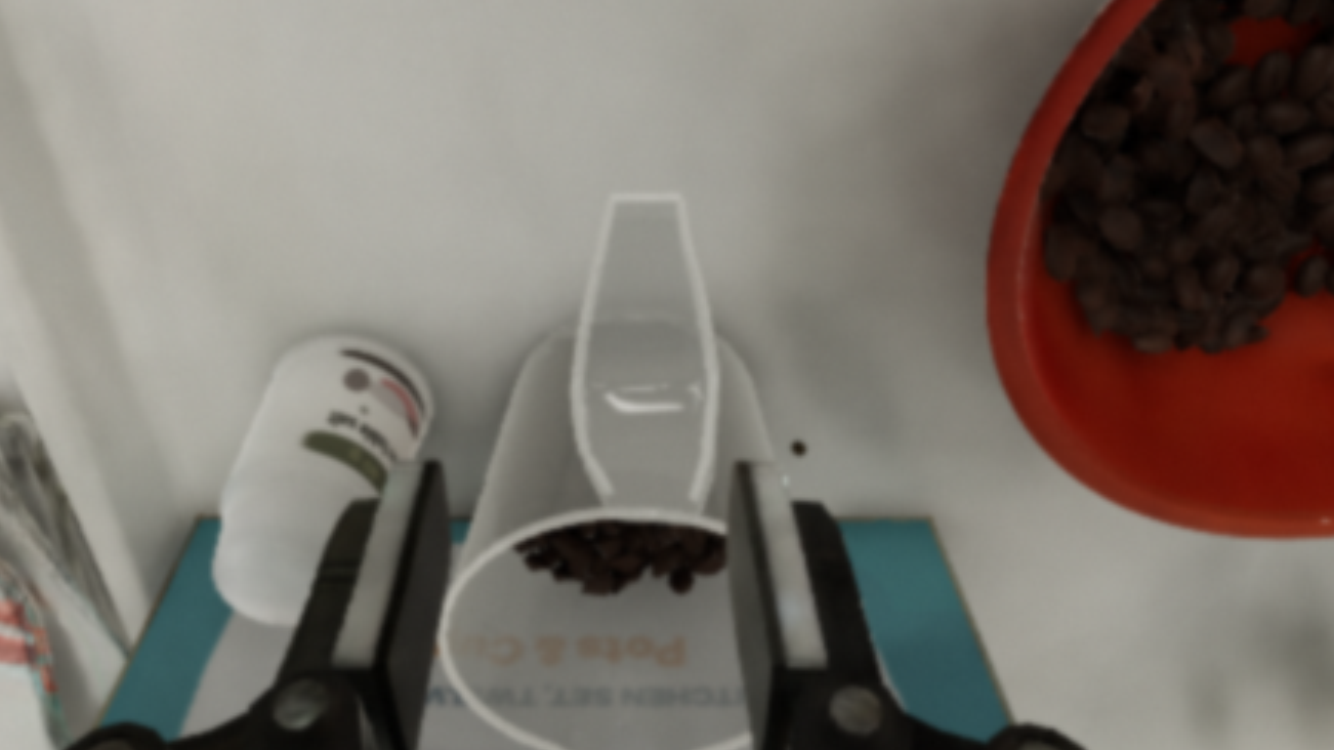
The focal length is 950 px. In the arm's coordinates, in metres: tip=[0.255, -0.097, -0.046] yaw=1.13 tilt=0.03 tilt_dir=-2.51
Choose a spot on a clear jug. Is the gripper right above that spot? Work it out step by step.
Clear jug: at (600, 450)
Going straight down, the gripper lands at: (594, 402)
Offset right in the picture ≈ 0.002 m
Offset up in the picture ≈ -0.009 m
Picture right, in the arm's axes = (cos(yaw), sin(yaw)) = (cos(1.13), sin(1.13)) = (0.427, 0.904)
Picture up, in the arm's axes = (-sin(yaw), cos(yaw)) = (-0.904, 0.427)
Move = offset right × picture right + offset up × picture up = 0.002 × (0.427, 0.904) + (-0.009) × (-0.904, 0.427) = (0.009, -0.002) m
Goal = tip + move = (0.255, -0.097) + (0.009, -0.002) = (0.264, -0.099) m
Distance to move = √(0.009² + (-0.002)²) = 0.009 m
Lined up (within 0.02 m)? 0.009 < 0.02, so yes
